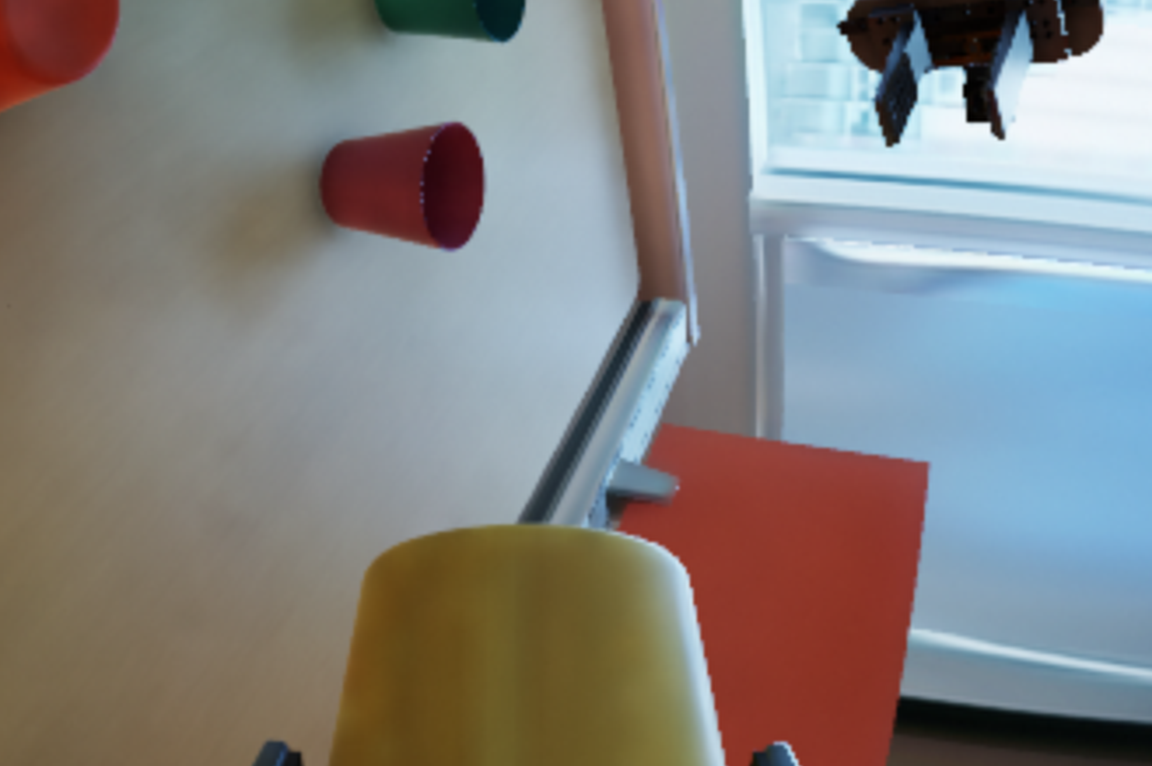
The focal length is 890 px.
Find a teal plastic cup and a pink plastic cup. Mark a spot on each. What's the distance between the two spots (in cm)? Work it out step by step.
Teal plastic cup: pixel (467, 1), depth ≈ 50.6 cm
Pink plastic cup: pixel (365, 187), depth ≈ 49.6 cm
Offset in the image plane ≈ 12.7 cm
Depth offset = 50.6 - 49.6 = 1.0 cm
Total distance = sqrt(offset in the image plane^2 + depth offset^2) = sqrt(12.7^2 + 1.0^2) = 12.7 cm
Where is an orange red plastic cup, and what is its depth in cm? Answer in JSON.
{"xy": [5, 8], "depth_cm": 23.3}
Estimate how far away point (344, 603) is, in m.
0.58
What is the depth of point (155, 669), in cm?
42.0
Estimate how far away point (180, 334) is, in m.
0.43
